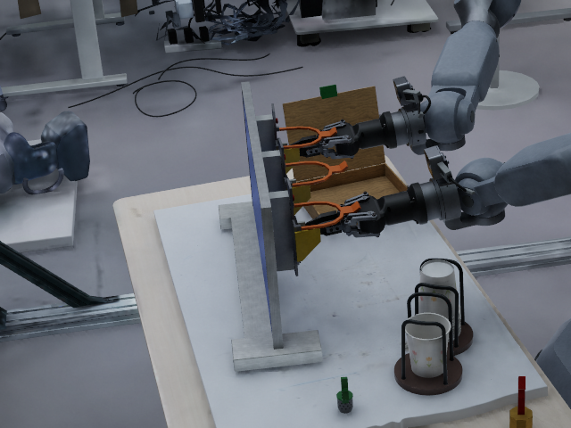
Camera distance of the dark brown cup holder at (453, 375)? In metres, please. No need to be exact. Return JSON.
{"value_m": 1.9}
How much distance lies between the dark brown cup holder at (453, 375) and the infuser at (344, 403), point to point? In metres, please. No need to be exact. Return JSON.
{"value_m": 0.2}
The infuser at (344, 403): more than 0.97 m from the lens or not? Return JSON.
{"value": true}
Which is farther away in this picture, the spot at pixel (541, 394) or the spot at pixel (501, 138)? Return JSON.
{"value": "spot at pixel (501, 138)"}
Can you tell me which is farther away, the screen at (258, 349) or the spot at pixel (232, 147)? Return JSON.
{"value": "spot at pixel (232, 147)"}
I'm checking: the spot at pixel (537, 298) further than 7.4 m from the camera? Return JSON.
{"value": false}
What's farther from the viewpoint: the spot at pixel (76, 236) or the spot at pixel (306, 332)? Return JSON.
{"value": "spot at pixel (76, 236)"}
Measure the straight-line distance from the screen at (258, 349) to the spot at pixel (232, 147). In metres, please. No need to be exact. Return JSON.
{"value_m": 2.2}
